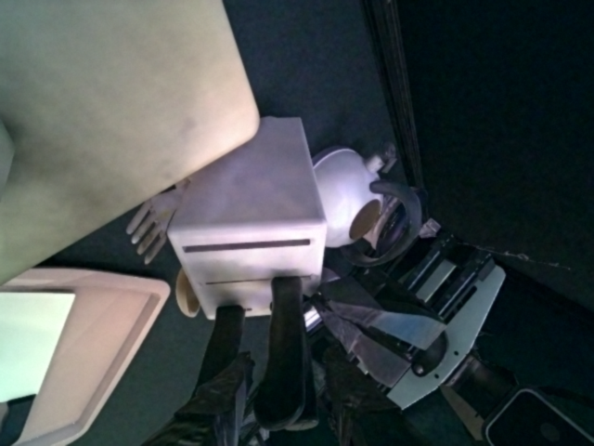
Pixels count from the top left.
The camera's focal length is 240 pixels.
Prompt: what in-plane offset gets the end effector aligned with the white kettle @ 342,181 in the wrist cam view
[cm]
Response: 5.0 cm to the right / 3.7 cm up.

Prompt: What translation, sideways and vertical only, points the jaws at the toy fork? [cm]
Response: 6.1 cm to the left / 4.7 cm up.

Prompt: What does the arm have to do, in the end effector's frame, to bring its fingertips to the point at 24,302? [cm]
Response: 18.0 cm to the left / 2.5 cm down / 6.5 cm forward.

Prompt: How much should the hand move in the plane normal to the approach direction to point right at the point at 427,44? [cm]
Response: 12.5 cm to the right / 16.1 cm up.

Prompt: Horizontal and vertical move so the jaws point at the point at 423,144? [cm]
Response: 20.0 cm to the right / 7.0 cm up.

